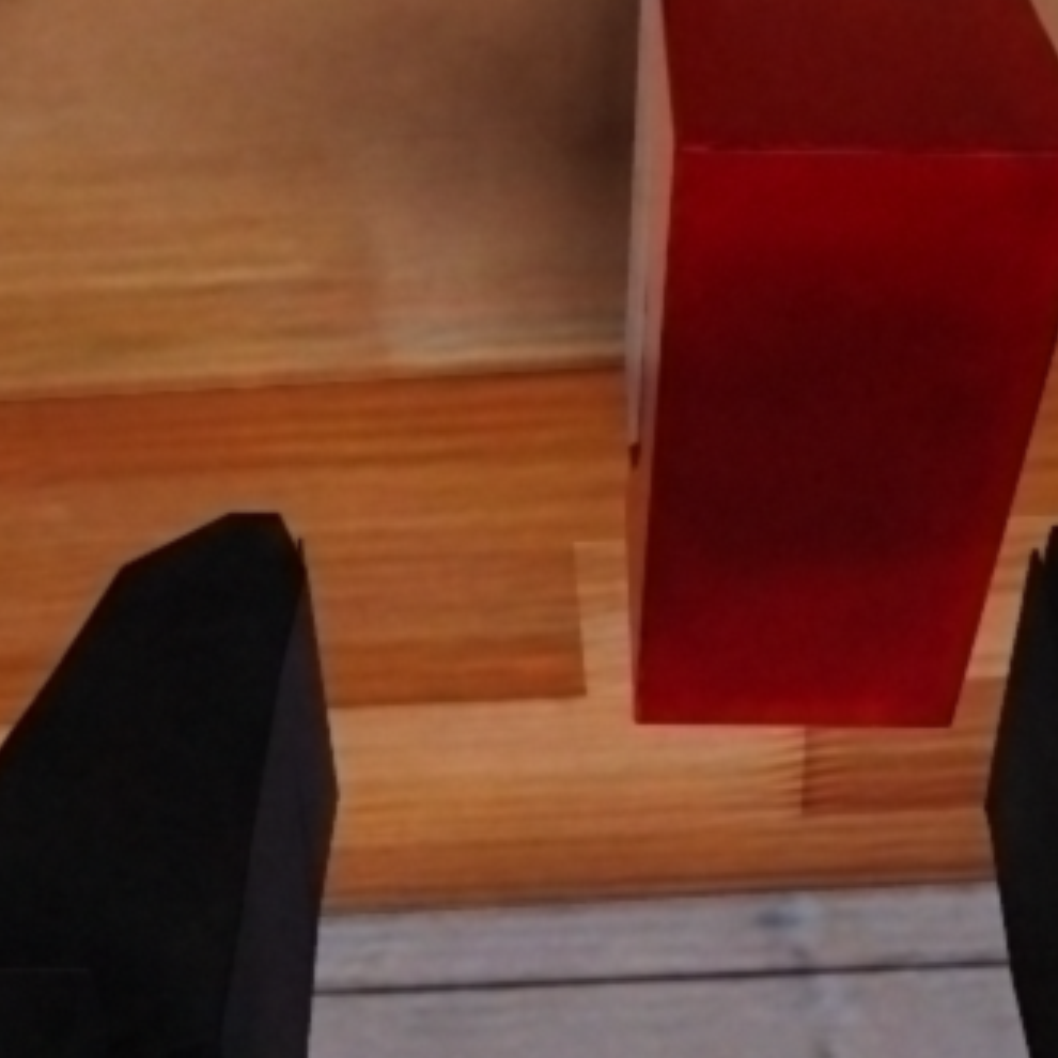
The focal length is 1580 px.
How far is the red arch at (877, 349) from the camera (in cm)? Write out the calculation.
Real size ≈ 3.0 cm
Endpoints: (645, 336), (1050, 359)
Size in pixels = √((1050 − 645)² + (359 − 336)²) = 406 px
Depth = focal length × real size / size in pixels = 1580 × 3.0 / 406 = 11.7 cm
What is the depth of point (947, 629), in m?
0.137
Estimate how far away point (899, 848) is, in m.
0.253
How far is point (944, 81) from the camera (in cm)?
11.3
